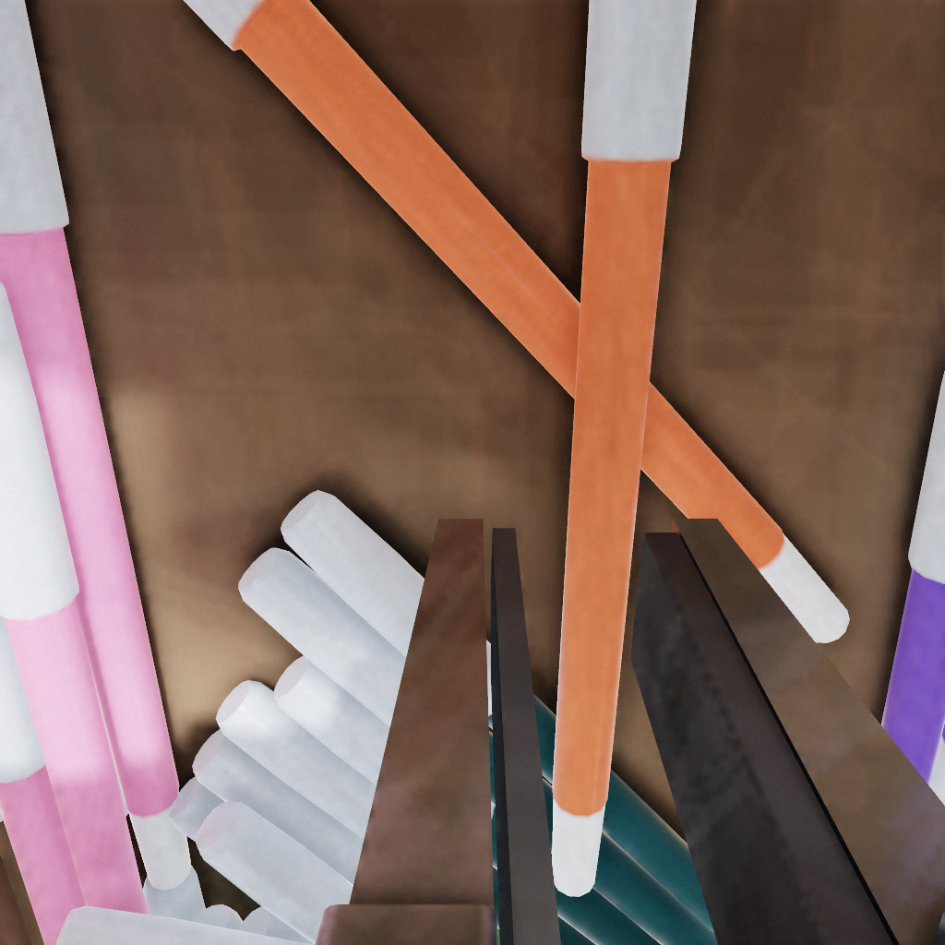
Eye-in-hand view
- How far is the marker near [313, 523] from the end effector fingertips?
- 3.9 cm
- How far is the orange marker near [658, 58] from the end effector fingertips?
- 4.9 cm
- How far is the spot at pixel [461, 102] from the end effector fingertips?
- 5.5 cm
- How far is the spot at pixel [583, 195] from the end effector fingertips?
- 4.7 cm
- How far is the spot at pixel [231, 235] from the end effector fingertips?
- 5.7 cm
